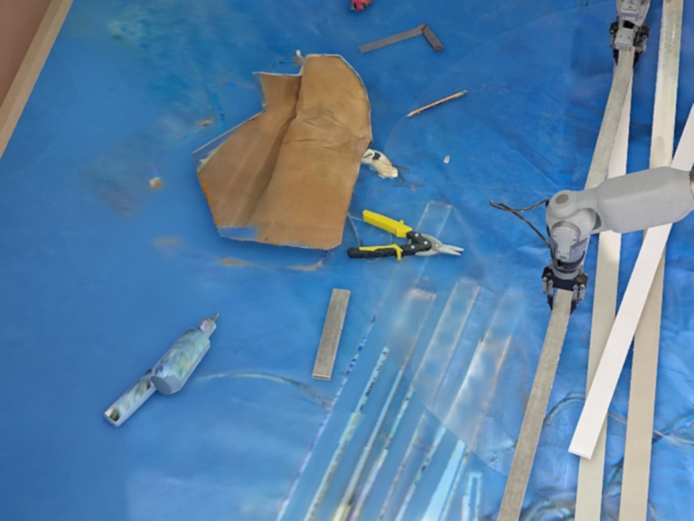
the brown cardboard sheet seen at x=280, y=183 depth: 3.38 m.
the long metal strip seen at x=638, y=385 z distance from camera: 3.04 m.
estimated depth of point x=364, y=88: 3.54 m.
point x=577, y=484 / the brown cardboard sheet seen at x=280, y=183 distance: 0.99 m.
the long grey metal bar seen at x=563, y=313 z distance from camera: 3.12 m.
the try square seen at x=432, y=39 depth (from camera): 3.76 m.
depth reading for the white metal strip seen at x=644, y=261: 3.23 m.
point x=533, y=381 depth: 3.01 m.
